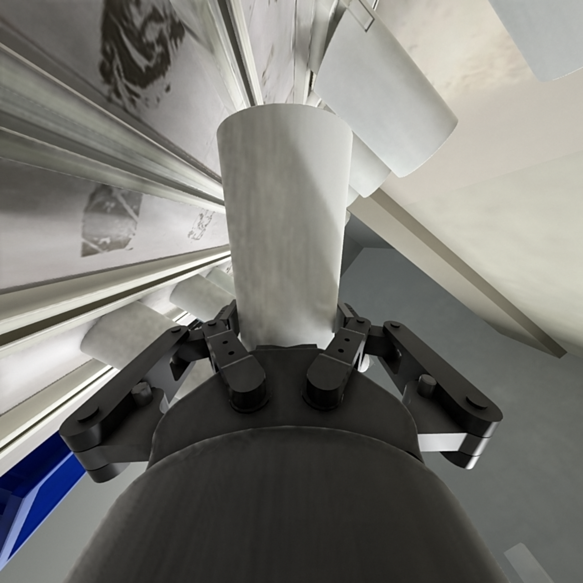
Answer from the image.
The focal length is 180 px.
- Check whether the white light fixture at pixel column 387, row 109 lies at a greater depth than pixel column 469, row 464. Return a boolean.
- True
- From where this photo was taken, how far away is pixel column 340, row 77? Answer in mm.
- 191mm or so.
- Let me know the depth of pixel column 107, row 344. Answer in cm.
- Roughly 19cm.
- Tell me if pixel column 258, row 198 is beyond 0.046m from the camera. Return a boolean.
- True
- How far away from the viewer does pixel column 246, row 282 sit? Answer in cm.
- The camera is 10cm from pixel column 246, row 282.
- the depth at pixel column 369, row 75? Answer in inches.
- Maybe 7in.
